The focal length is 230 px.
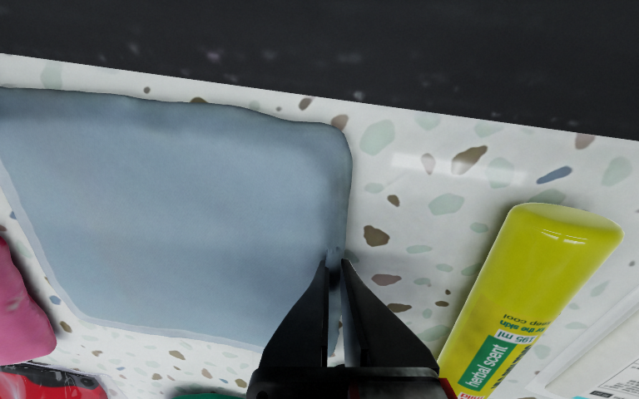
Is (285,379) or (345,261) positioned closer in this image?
(285,379)

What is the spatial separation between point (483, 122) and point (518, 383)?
0.775 feet

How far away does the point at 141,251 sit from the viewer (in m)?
0.17

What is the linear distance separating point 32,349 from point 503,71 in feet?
1.46

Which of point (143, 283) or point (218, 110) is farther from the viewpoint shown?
point (143, 283)

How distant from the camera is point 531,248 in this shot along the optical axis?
112mm

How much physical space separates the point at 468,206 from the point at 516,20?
0.09m

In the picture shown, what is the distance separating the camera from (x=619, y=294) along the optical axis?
149mm

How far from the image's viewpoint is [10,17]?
11.8cm

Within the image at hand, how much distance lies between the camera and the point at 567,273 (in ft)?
0.36

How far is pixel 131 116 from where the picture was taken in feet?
0.42

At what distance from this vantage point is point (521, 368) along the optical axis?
19.2cm

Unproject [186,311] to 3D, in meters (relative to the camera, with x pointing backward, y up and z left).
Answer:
(-0.201, -0.098, 0.117)

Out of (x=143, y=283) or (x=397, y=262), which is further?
(x=143, y=283)

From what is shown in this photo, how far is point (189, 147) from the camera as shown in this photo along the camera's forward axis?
0.13 meters

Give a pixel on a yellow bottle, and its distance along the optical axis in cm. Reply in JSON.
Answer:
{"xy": [485, 340], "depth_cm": 14.2}

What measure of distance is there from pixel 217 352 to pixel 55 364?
252 mm

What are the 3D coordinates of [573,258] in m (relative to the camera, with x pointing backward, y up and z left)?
(-0.106, -0.028, -0.118)
